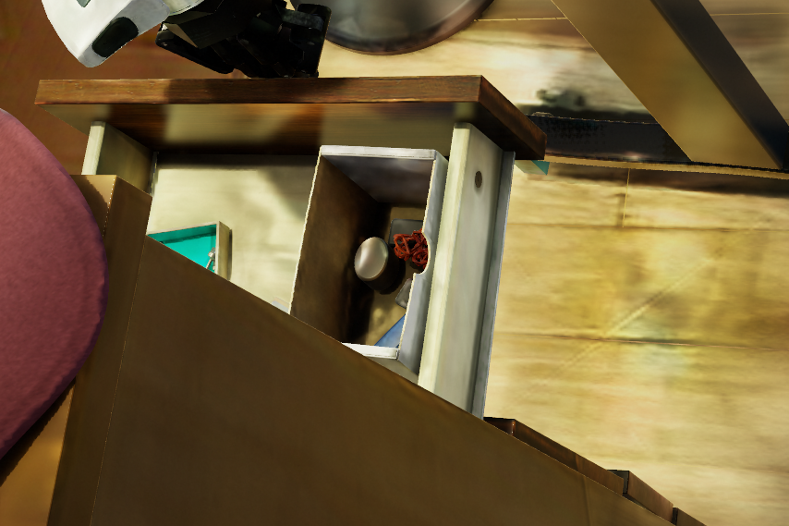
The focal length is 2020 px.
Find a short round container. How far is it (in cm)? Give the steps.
Pixel: (370, 262)
Opposite edges: (359, 246), (393, 280)
Span in the image = sqrt((393 - 359)**2 + (280 - 246)**2) = 48 px
Actual span ~ 3.3 cm
Depth = focal length * actual span / span in the image = 2020 * 3.3 / 48 = 138.9 cm
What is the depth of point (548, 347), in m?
2.402
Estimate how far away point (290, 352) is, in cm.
105.8
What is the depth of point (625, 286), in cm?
238.5
